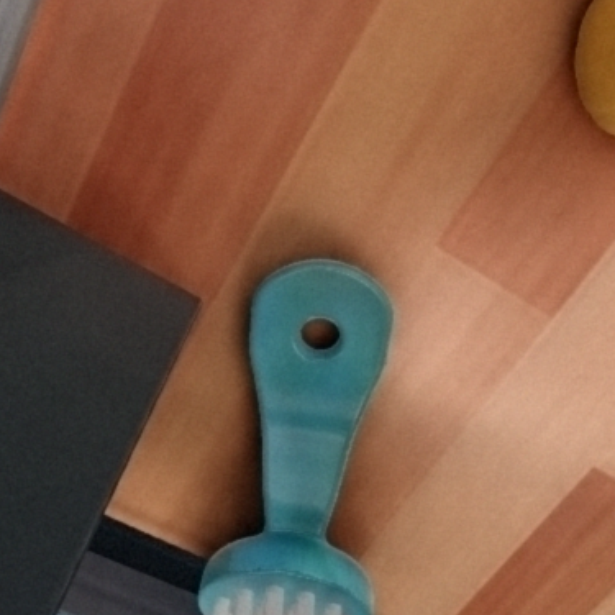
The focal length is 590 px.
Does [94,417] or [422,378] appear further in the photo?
[422,378]

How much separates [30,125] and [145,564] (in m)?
0.82

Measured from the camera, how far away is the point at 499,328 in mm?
126

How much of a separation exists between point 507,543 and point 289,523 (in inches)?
2.32

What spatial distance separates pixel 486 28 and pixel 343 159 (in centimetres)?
3.2

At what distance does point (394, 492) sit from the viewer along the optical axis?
0.452 feet

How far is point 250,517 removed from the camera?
0.456 ft

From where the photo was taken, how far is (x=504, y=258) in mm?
122

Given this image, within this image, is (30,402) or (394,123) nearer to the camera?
(30,402)

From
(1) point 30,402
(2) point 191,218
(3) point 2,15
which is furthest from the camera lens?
(2) point 191,218

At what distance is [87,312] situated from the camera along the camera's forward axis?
84mm

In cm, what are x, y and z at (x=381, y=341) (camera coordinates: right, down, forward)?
(1.5, 0.7, 11.7)

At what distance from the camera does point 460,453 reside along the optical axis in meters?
0.14

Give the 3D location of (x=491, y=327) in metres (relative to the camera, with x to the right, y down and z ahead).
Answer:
(0.039, 0.005, 0.126)

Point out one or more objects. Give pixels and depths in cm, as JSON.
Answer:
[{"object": "blue brush", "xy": [294, 587], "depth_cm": 11.7}]

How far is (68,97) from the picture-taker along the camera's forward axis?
0.365 ft

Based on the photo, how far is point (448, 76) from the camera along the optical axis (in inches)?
4.41
